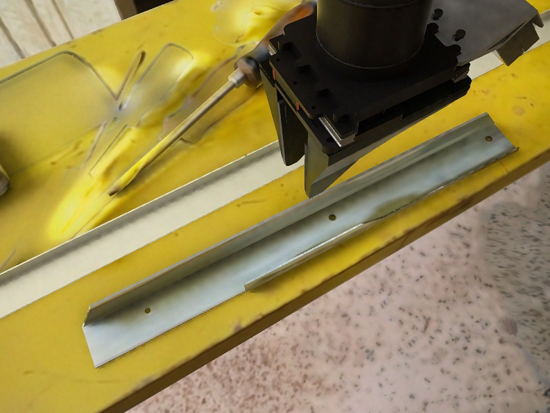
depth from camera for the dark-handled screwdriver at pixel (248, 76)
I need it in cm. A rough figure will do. 45
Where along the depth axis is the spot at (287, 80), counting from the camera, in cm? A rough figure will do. 26
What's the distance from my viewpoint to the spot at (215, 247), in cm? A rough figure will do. 36
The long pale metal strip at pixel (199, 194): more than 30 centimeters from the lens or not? yes
